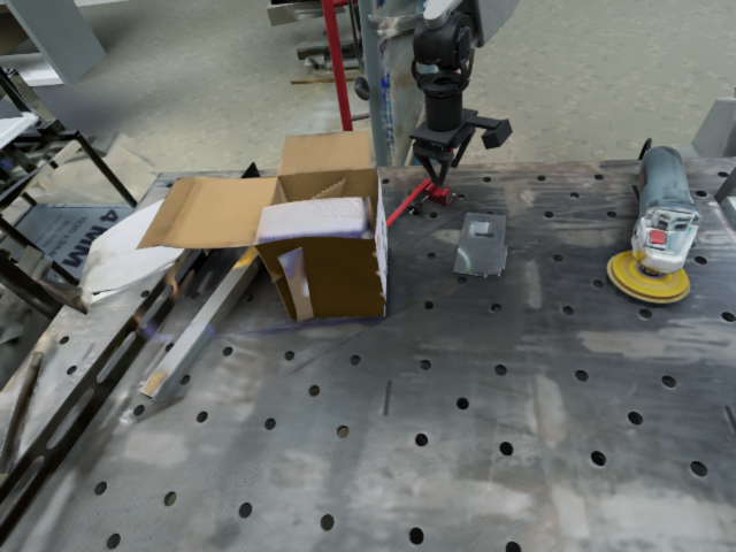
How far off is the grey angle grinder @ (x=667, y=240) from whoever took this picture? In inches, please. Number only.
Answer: 20.5
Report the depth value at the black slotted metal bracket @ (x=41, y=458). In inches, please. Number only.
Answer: 20.9
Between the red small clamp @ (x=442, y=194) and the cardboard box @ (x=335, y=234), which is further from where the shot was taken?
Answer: red small clamp
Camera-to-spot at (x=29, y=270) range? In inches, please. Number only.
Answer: 50.6
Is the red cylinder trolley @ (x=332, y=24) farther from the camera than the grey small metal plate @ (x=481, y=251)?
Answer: Yes
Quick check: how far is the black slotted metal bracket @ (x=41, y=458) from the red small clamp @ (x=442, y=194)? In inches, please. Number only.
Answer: 28.5
